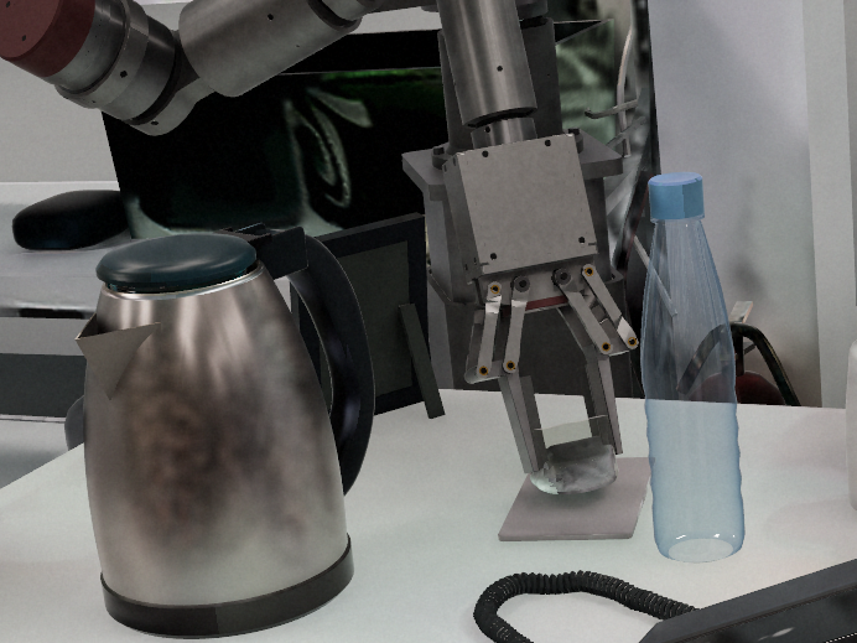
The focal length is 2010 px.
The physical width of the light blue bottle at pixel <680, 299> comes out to 2.1 inches.
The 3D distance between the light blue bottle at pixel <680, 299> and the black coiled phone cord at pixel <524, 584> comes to 7.5 inches.
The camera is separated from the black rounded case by 115.3 inches.
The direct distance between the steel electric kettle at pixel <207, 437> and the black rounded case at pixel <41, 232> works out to 73.0 inches.
